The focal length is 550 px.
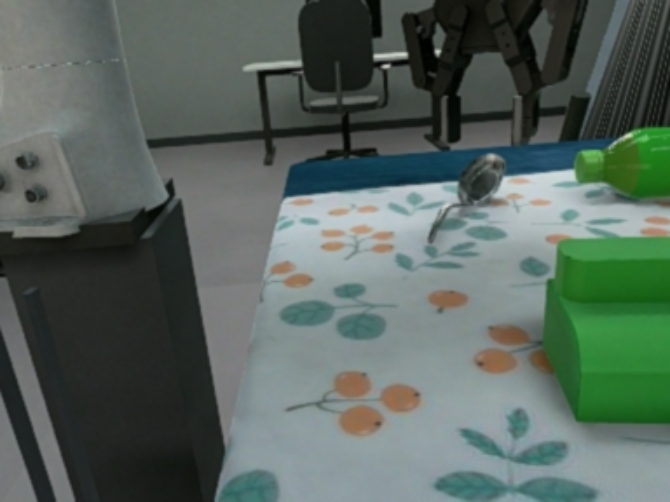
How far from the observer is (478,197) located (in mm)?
533

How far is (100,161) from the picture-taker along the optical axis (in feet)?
1.654

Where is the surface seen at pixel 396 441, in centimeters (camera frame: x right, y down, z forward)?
(2.6, 7.9, 22.7)

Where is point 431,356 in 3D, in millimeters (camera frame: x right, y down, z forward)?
(50, 55, 286)

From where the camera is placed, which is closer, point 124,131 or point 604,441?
point 604,441

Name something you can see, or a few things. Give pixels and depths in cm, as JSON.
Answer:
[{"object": "green toy block", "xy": [611, 366], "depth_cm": 22.2}, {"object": "silver metal spoon", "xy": [494, 166], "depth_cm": 54.3}]

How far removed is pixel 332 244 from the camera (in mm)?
450

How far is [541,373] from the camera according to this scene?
0.265m

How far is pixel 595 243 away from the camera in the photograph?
0.258 meters

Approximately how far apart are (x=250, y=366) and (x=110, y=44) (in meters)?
0.365

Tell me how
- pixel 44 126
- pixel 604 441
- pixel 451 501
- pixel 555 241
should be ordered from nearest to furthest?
1. pixel 451 501
2. pixel 604 441
3. pixel 555 241
4. pixel 44 126

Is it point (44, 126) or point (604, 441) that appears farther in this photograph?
point (44, 126)

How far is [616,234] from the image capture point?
42.7 centimetres

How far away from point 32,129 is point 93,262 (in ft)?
0.419

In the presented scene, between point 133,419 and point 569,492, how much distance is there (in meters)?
0.496

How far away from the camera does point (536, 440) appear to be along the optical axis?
223 millimetres

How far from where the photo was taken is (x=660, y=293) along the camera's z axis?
0.242m

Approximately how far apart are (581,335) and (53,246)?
0.447 m
